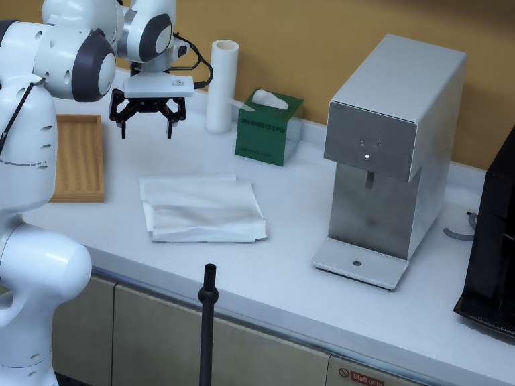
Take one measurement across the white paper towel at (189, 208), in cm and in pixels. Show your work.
Real size: about 24.5 cm
Edge pixels: (143, 208), (259, 208)
Apparent size = 259 - 143 = 116 px
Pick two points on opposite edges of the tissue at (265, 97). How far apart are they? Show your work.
Real size: about 7.2 cm
Edge pixels: (254, 95), (285, 102)
Apparent size = sqrt((285 - 254)^2 + (102 - 95)^2) = 32 px
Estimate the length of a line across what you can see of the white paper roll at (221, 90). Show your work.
Real size: about 22.1 cm
Edge pixels: (218, 133), (225, 39)
Apparent size = sqrt((225 - 218)^2 + (133 - 39)^2) = 94 px
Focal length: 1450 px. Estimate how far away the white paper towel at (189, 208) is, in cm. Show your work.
Distance from the camera = focal length * real size / apparent size = 1450 * 24.5 / 116 = 306.2 cm
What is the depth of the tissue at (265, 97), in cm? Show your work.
Distance from the camera = focal length * real size / apparent size = 1450 * 7.2 / 32 = 326.2 cm
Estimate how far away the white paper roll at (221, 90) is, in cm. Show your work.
Distance from the camera = focal length * real size / apparent size = 1450 * 22.1 / 94 = 340.9 cm
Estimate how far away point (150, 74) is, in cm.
275.8
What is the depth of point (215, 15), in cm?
329.1
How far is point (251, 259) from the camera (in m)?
2.931
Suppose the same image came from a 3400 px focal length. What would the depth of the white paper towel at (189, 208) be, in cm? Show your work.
Distance from the camera = focal length * real size / apparent size = 3400 * 24.5 / 116 = 718.1 cm
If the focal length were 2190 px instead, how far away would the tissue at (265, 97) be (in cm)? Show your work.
Distance from the camera = focal length * real size / apparent size = 2190 * 7.2 / 32 = 492.8 cm
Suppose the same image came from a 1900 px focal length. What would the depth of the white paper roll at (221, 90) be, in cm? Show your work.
Distance from the camera = focal length * real size / apparent size = 1900 * 22.1 / 94 = 446.7 cm
